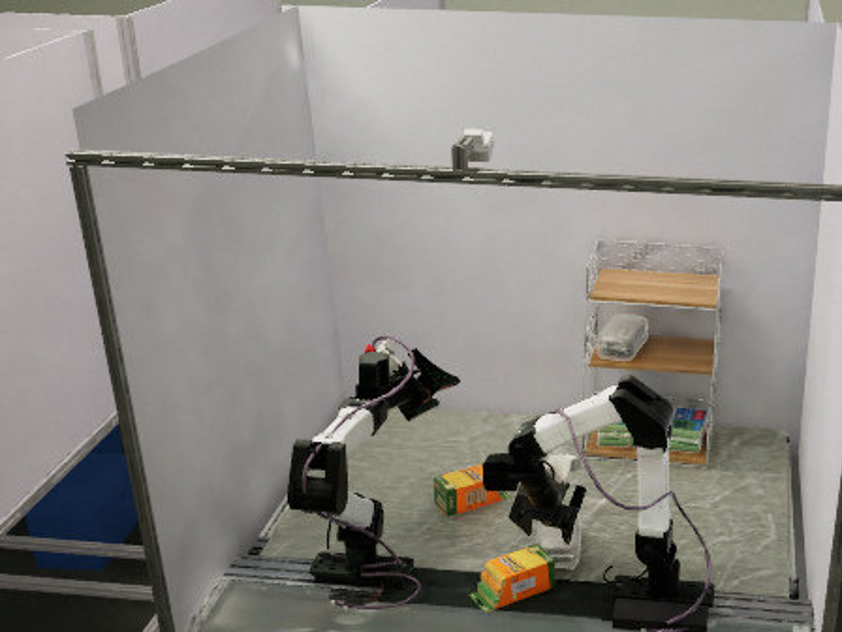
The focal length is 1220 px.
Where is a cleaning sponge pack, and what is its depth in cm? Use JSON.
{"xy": [497, 589], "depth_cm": 238.2}
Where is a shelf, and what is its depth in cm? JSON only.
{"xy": [654, 284], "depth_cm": 284.1}
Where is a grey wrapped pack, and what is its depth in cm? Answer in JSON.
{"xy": [611, 341], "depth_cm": 282.4}
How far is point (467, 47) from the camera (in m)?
2.76
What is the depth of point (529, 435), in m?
2.29
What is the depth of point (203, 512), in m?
2.38
